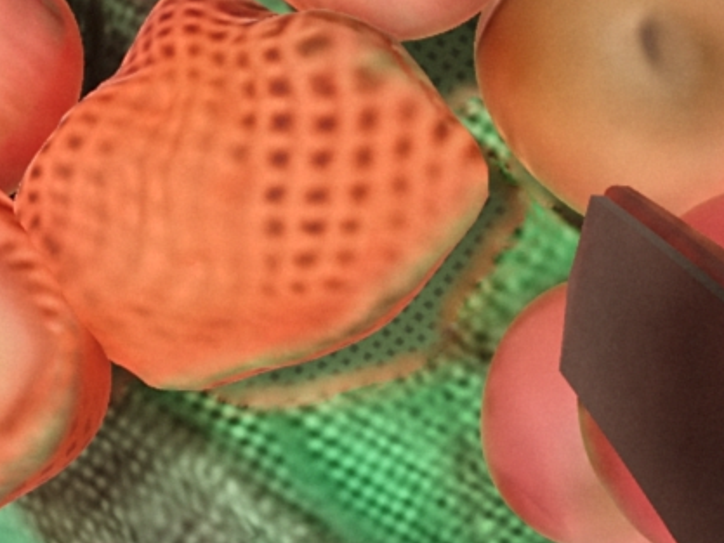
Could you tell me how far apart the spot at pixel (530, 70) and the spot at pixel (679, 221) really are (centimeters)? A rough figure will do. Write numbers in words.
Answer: ten centimetres
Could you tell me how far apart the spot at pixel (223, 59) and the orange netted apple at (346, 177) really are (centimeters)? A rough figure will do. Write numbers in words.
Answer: four centimetres
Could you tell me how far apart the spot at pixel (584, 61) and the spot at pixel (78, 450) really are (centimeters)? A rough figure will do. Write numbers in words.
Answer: fifteen centimetres
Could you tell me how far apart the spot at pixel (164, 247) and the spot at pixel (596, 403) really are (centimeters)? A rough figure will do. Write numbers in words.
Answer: twelve centimetres
